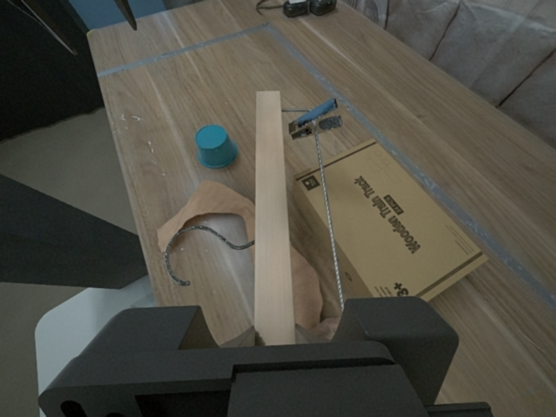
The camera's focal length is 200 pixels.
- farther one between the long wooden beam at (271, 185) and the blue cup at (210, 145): the blue cup
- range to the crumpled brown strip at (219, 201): 0.325 metres
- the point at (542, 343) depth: 0.253 metres
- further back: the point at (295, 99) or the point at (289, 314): the point at (295, 99)
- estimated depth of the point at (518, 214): 0.324 metres
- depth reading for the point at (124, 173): 0.371 metres
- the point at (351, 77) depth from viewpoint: 0.471 metres
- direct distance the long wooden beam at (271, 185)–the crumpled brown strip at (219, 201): 0.171 metres
